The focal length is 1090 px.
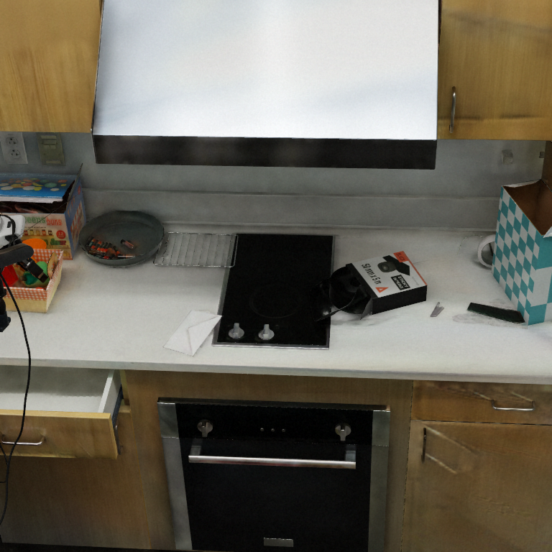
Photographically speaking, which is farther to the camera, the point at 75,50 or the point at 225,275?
the point at 225,275

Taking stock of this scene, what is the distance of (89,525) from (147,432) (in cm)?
45.0

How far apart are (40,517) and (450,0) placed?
1.873 m

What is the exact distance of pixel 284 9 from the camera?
2446 millimetres

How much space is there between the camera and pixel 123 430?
2.943m

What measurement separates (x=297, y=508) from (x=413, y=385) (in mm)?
551

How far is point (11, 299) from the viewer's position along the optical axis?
9.478ft

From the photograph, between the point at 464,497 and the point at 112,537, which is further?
the point at 112,537

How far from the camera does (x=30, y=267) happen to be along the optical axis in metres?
2.832

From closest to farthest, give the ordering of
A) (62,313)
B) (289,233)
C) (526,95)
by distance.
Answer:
(526,95) < (62,313) < (289,233)

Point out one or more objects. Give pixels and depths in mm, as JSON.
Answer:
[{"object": "white paper", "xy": [198, 323], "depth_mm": 2865}, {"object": "product box", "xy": [379, 280], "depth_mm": 2902}, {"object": "dark grey pan", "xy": [118, 225], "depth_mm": 3230}]

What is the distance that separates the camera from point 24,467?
306.7 cm

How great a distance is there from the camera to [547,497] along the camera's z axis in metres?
2.976

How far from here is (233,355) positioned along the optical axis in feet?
9.082

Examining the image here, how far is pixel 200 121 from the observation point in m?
2.395

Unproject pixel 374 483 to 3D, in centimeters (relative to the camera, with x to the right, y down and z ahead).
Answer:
(26.8, 56.1, 295.7)

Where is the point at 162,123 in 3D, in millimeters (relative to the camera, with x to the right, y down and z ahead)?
(-249, -336, 2401)

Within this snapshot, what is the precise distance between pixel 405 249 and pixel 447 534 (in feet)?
2.680
